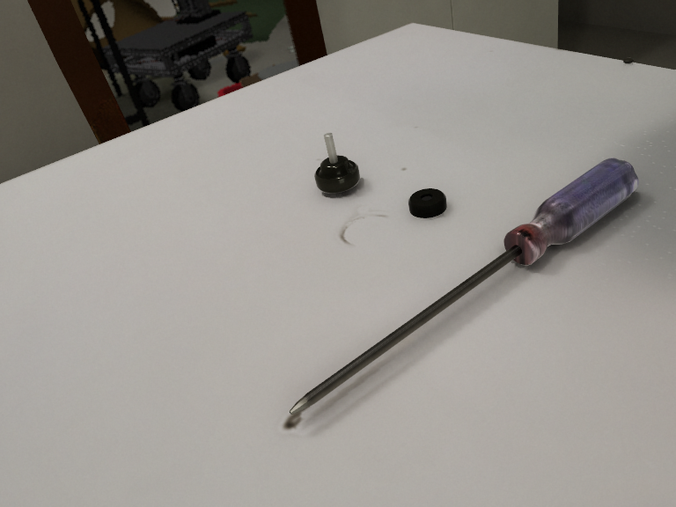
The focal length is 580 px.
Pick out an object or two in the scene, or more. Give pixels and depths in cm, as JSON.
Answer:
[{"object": "small black cap nut", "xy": [429, 202], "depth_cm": 30.7}, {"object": "screwdriver", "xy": [554, 230], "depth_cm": 25.8}, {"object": "black knob screw", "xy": [347, 176], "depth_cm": 34.0}]

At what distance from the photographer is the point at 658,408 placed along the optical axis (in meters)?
0.191

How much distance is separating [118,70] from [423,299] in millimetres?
1385

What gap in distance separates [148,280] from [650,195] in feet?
0.860

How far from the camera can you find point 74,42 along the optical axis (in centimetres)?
134.7

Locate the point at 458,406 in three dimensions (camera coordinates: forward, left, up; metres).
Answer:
(0.208, -0.043, -0.055)

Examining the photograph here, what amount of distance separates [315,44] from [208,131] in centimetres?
125.2

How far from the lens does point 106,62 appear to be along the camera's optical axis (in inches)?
55.30

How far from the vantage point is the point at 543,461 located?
18.4 cm

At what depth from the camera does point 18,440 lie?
237 millimetres

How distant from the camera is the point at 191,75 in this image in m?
1.514

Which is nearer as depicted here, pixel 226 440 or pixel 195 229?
pixel 226 440

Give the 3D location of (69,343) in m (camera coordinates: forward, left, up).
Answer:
(0.283, 0.131, -0.044)

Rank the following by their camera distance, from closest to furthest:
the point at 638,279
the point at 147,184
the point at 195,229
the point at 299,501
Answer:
1. the point at 299,501
2. the point at 638,279
3. the point at 195,229
4. the point at 147,184

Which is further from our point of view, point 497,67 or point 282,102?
point 282,102

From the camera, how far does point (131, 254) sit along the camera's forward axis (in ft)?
1.118

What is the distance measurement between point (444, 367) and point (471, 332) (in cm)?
2.2

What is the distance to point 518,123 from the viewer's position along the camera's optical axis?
0.379m
